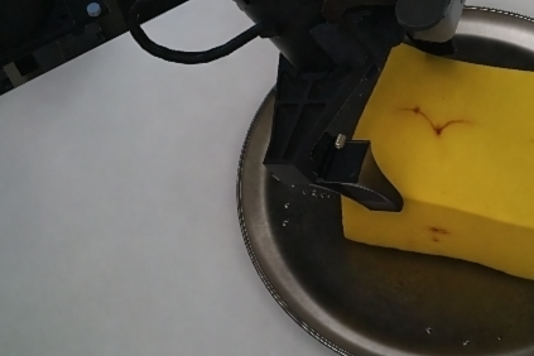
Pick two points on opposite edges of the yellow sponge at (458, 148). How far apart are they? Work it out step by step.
Actual size ~ 11.4 cm
Endpoints: (436, 254), (476, 64)
Apparent size = sqrt((476 - 436)**2 + (254 - 64)**2) = 194 px
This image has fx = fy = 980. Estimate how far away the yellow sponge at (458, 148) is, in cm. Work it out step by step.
Distance from the camera = focal length * actual size / apparent size = 980 * 11.4 / 194 = 57.6 cm
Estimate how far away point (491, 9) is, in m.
0.661
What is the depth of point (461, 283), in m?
0.570
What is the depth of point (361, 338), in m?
0.553
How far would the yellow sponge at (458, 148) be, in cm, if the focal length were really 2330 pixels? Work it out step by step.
Distance from the camera = focal length * actual size / apparent size = 2330 * 11.4 / 194 = 136.9 cm
